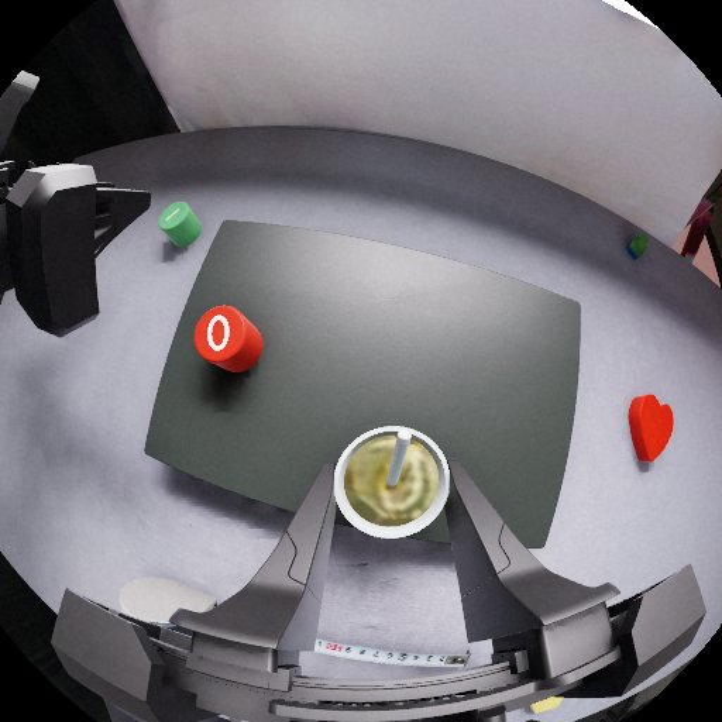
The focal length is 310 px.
<question>Let me know the depth of the green cylinder seen at column 184, row 230. (in inches)</question>
<answer>7.8</answer>
<question>Let me know the depth of the red heart block seen at column 655, row 420. (in inches)</question>
<answer>6.6</answer>
<question>Let me know the depth of the red cylinder seen at column 222, row 323. (in inches)</question>
<answer>5.3</answer>
<question>Let me know the depth of the small bowl seen at column 368, row 491. (in inches)</question>
<answer>4.3</answer>
<question>Let me know the depth of the point at column 76, row 267. (in inches)</question>
<answer>2.8</answer>
<question>Let me know the depth of the point at column 251, row 556. (in inches)</question>
<answer>6.6</answer>
<question>Estimate the extra distance from the camera to the point at column 119, row 502 compared with the point at column 387, row 504. (in inches)</question>
<answer>2.5</answer>
<question>How far away does the point at column 539, row 265 sit from the point where this was shot? (in inches)</question>
<answer>8.3</answer>
